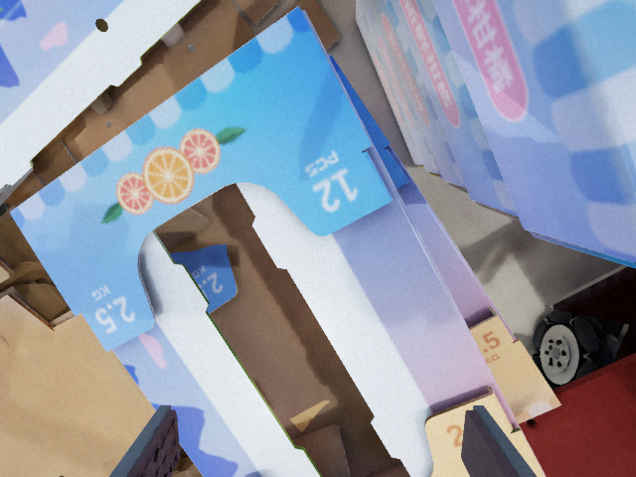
Prompt: How far is the spot at (140, 49) from where the fingertips are?
a. 36.7 cm b. 19.0 cm
Response: a. 36.7 cm

Prompt: Are my finger tips less than 20 cm off from the spot at (592, 206)?
a. Yes b. No
Response: a. Yes

Prompt: Work out how far the gripper fingertips are from the spot at (584, 235).
a. 9.5 cm b. 13.7 cm
Response: b. 13.7 cm

